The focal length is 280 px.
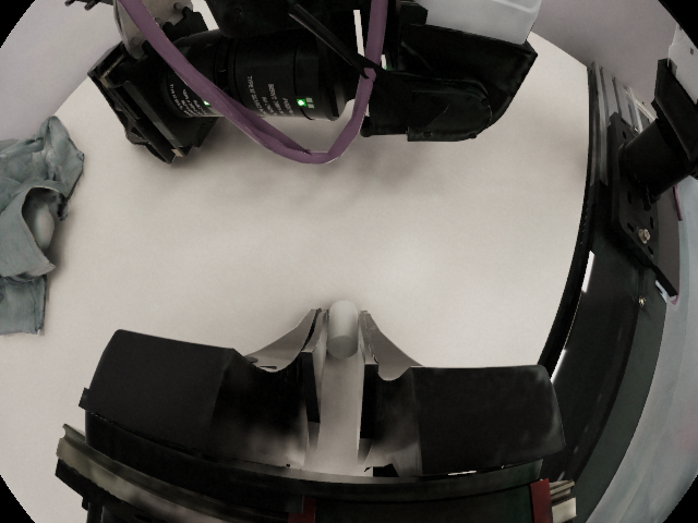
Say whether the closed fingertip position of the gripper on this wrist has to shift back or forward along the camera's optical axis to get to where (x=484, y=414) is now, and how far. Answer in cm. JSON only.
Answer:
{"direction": "back", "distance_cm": 10.8}

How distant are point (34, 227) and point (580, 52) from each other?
791mm

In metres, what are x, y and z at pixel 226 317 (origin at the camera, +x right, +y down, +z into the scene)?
(-0.072, 0.033, 0.153)

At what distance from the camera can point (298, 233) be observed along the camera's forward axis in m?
0.167

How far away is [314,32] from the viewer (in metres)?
0.072

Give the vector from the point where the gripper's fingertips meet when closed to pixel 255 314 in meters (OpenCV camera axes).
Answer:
(-0.051, 0.014, 0.020)

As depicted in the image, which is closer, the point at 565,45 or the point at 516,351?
the point at 516,351

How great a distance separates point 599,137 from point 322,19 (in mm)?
327

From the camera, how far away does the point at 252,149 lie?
187 millimetres

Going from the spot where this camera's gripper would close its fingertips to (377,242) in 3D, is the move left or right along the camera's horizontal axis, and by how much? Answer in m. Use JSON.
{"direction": "right", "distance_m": 0.019}

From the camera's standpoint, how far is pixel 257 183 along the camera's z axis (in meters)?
0.178

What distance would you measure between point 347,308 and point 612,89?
0.524 meters

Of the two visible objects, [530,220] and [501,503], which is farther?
[530,220]

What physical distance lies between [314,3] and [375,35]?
2.8 centimetres

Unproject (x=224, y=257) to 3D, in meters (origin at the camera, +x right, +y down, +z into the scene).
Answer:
(-0.078, -0.002, 0.163)

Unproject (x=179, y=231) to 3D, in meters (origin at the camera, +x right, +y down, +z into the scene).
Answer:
(-0.117, -0.021, 0.169)

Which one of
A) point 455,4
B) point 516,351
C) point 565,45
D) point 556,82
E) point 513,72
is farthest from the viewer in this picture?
point 565,45

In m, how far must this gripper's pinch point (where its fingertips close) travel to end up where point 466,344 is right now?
0.078

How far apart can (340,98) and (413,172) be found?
0.250 feet

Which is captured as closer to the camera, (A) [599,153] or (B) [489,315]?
(B) [489,315]

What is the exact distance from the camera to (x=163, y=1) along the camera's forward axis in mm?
83

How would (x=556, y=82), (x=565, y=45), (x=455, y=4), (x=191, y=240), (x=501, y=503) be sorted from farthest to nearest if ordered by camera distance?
(x=565, y=45) > (x=556, y=82) > (x=191, y=240) > (x=455, y=4) > (x=501, y=503)

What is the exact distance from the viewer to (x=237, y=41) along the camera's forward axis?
98mm

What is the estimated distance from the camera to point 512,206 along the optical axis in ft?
0.568

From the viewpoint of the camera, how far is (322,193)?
175 millimetres

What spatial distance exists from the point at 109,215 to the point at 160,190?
5.9cm

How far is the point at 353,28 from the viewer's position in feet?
0.303
